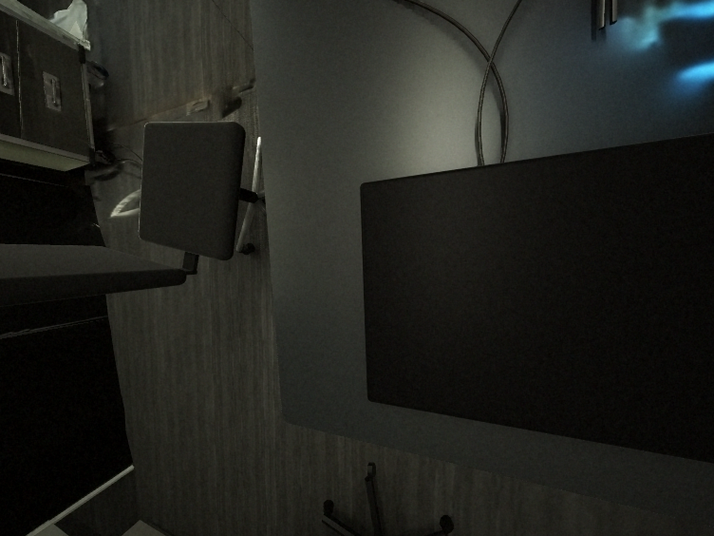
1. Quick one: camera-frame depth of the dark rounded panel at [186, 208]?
Roughly 82.6 cm
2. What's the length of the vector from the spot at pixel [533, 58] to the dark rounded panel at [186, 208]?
Roughly 96.6 cm
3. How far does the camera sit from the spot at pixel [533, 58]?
Roughly 26.4 cm
